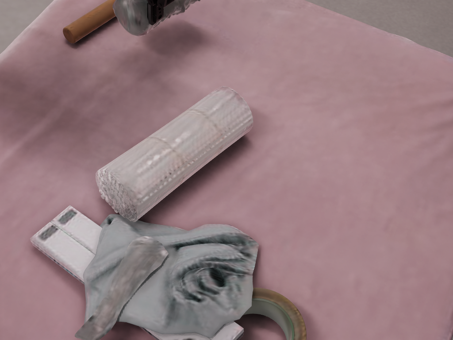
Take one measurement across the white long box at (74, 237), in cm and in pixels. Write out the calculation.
True size: about 6.7 cm
Opposite edges: (56, 262), (89, 219)
Size in pixels = sqrt((89 - 56)^2 + (262 - 219)^2) = 54 px
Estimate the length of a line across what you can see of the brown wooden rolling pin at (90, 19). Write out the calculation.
True size: about 2.6 cm
Opposite edges: (86, 13), (96, 28)
Size in pixels = sqrt((96 - 86)^2 + (28 - 13)^2) = 18 px
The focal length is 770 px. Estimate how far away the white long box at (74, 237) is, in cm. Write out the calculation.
Depth = focal length * true size / size in pixels = 770 * 6.7 / 54 = 95.5 cm
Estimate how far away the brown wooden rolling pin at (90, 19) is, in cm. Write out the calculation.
Depth = focal length * true size / size in pixels = 770 * 2.6 / 18 = 111.2 cm
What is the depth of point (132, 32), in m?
1.081
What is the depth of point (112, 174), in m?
0.922
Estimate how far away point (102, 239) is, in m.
0.905
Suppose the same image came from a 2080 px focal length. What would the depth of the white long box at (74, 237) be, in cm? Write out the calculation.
Depth = focal length * true size / size in pixels = 2080 * 6.7 / 54 = 258.1 cm
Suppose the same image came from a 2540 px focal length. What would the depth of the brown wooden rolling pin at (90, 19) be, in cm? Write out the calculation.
Depth = focal length * true size / size in pixels = 2540 * 2.6 / 18 = 366.9 cm
